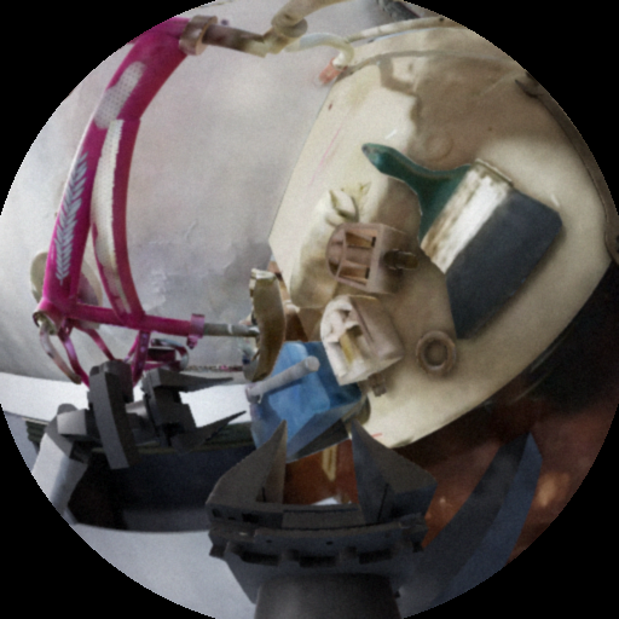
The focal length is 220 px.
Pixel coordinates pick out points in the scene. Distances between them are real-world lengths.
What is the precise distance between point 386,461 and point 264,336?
0.851 feet

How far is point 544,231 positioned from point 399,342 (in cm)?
14.9

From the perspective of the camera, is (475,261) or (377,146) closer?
(475,261)

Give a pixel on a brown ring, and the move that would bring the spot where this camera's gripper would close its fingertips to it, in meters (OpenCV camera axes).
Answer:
(438,370), offset (0.093, -0.035, 0.008)

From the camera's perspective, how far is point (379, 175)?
0.20 meters

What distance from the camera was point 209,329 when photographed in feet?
1.02

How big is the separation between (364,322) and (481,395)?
0.11 metres

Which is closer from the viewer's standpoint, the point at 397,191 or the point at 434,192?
the point at 434,192

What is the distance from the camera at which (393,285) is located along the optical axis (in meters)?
0.19

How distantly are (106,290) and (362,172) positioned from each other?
35.3cm

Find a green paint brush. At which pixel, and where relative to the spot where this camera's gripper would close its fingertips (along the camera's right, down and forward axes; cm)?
(462,208), offset (9.9, -15.2, -2.2)

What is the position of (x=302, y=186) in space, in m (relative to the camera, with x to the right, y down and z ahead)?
(-0.012, -0.219, 0.356)

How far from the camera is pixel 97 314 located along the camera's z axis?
0.727 ft

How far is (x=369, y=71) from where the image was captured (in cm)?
18.6

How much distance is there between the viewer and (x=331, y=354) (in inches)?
8.72

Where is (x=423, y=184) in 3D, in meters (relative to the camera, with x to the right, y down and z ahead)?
(0.093, -0.102, 0.145)

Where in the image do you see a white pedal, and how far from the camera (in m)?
[363, 345], 0.197 m

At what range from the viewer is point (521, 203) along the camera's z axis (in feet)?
0.26

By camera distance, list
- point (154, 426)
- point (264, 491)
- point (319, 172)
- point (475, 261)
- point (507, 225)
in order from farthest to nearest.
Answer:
1. point (319, 172)
2. point (154, 426)
3. point (475, 261)
4. point (507, 225)
5. point (264, 491)

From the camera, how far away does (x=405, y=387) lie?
18.0cm
